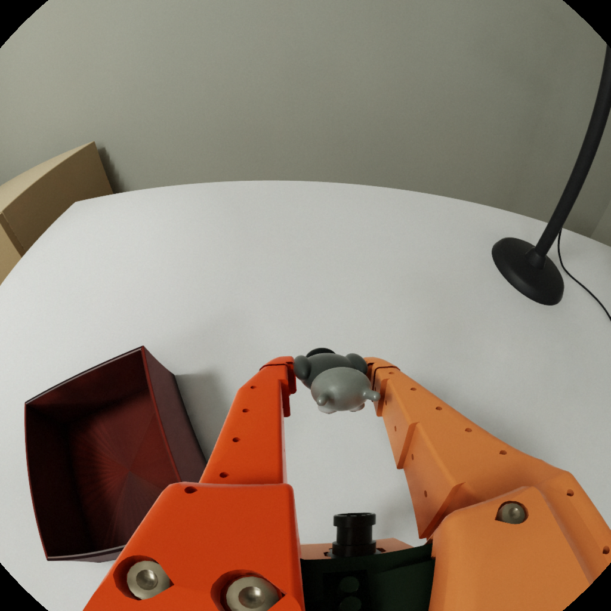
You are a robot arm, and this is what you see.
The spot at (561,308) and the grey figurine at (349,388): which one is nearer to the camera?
The grey figurine at (349,388).
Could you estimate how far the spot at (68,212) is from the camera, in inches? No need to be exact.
16 inches.
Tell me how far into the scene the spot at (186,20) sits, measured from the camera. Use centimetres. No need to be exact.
37 centimetres.
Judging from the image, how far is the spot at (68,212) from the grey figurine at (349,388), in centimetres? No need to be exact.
66 centimetres.
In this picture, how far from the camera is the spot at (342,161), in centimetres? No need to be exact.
67 centimetres.
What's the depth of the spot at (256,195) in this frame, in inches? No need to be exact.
15 inches.
